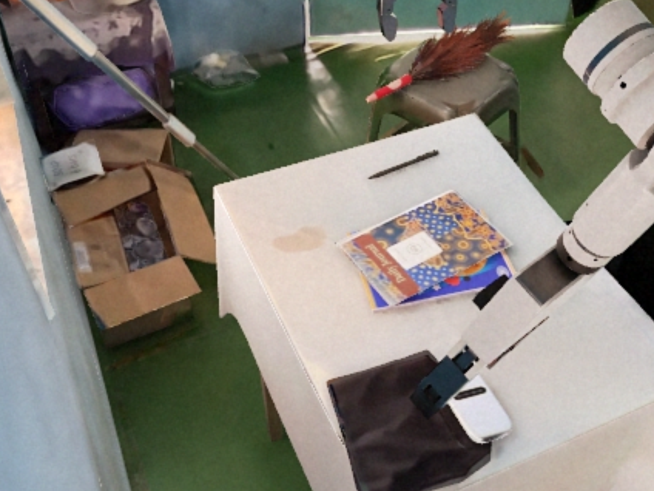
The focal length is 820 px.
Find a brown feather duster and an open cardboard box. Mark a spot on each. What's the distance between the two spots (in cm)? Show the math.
Brown feather duster: pixel (455, 54), depth ≈ 196.8 cm
Open cardboard box: pixel (168, 196), depth ≈ 212.1 cm
Offset across the image ≈ 79.1 cm
Depth offset = 212.1 - 196.8 = 15.3 cm
Total distance = √(offset across the image² + depth offset²) = √(79.1² + 15.3²) = 80.6 cm
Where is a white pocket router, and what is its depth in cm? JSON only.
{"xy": [471, 406], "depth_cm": 105.7}
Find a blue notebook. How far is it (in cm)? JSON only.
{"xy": [465, 283], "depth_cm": 121.6}
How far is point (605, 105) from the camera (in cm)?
63.6
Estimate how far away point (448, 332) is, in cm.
116.3
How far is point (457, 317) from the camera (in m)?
1.182
